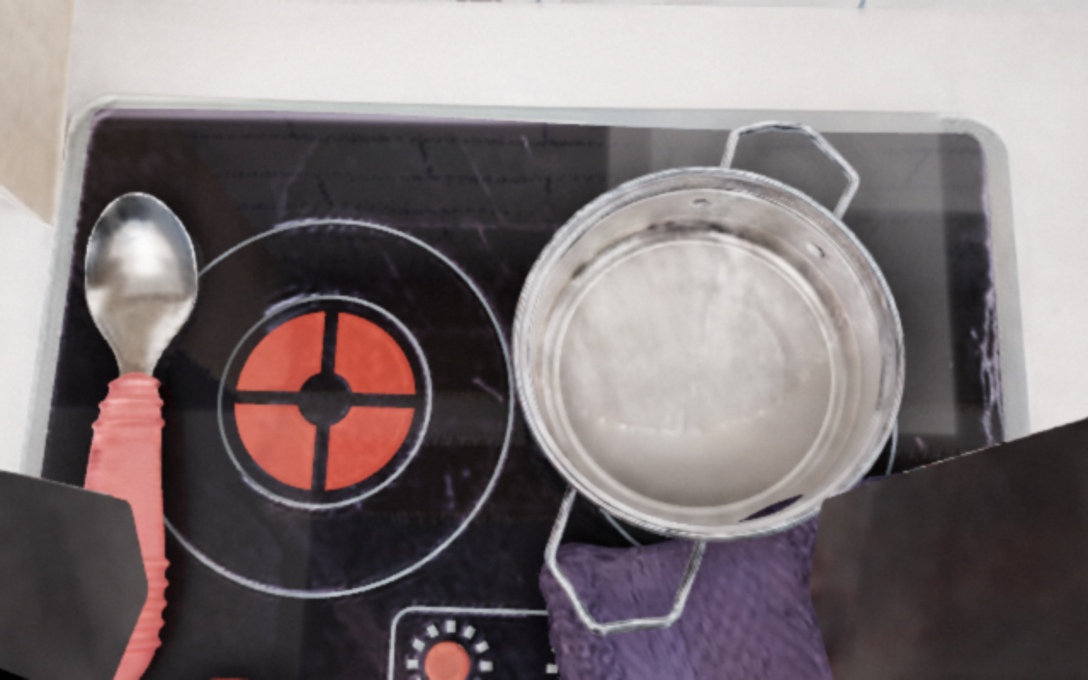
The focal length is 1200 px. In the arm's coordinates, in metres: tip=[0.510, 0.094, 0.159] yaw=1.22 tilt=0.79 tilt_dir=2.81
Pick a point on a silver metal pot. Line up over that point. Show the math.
Silver metal pot: pixel (657, 293)
Going straight down, the gripper lands at: (536, 625)
Offset right in the picture ~ 0.034 m
Offset up in the picture ~ 0.092 m
Picture right, in the arm's axes = (cos(yaw), sin(yaw)) = (cos(1.22), sin(1.22)) = (0.344, 0.939)
Picture up, in the arm's axes = (-sin(yaw), cos(yaw)) = (-0.939, 0.344)
Move = offset right * picture right + offset up * picture up = 0.034 * (0.344, 0.939) + 0.092 * (-0.939, 0.344) = (-0.075, 0.064) m
Goal = tip + move = (0.510, 0.094) + (-0.075, 0.064) = (0.435, 0.158) m
Distance to move = sqrt((-0.075)**2 + 0.064**2) = 0.099 m
Lined up to begin with (within 0.02 m)? 0.099 >= 0.02, so no
